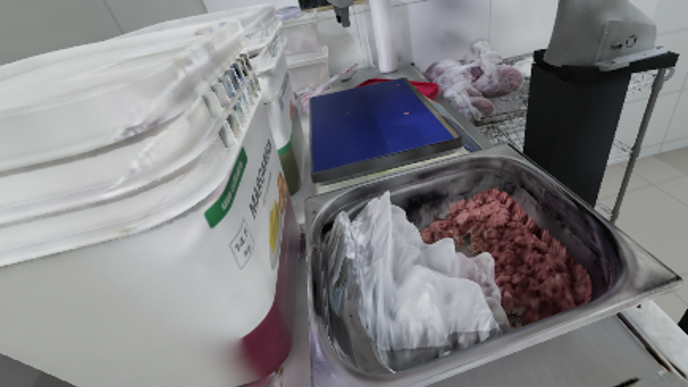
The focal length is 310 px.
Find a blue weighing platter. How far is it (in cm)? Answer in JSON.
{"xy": [370, 111], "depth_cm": 59.2}
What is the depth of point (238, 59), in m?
0.317
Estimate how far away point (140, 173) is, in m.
0.175
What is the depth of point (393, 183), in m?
0.439
